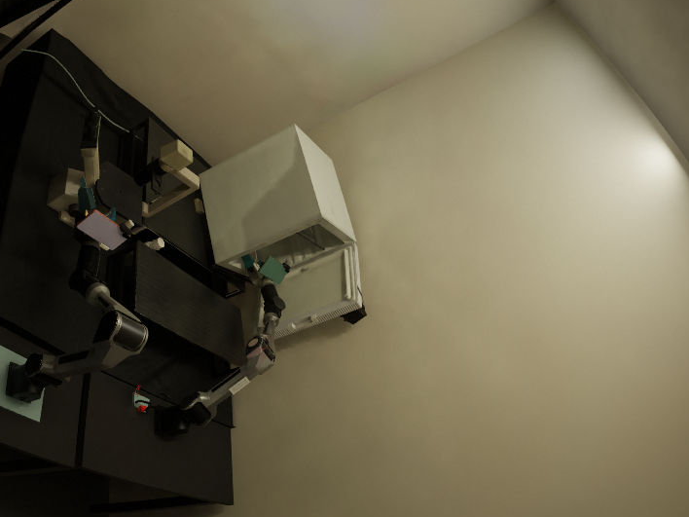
Depth-wise, which is further back, the low stand @ 206,318 or the beige microscope @ 129,199?
The low stand is the more distant one.

Depth-wise, which is further back, the surface at 645,290 or the surface at 251,108?
The surface at 251,108 is the more distant one.

Depth-wise, which is further back, the surface at 307,76 or the surface at 45,481?
The surface at 307,76 is the more distant one.

Depth-wise, which is further back, the surface at 362,418 or the surface at 221,137?
The surface at 221,137 is the more distant one.

Could you estimate how far the surface at 422,76 is from the camera? Answer in cm.
Around 235 centimetres.

How much is the distance from the surface at 45,481 to the beige microscope @ 129,199? Answer in cm.
Looks like 126 centimetres.

Determine the distance from the surface at 307,76 to the low stand @ 206,318. Answer in cm.
About 117 centimetres, straight-line.

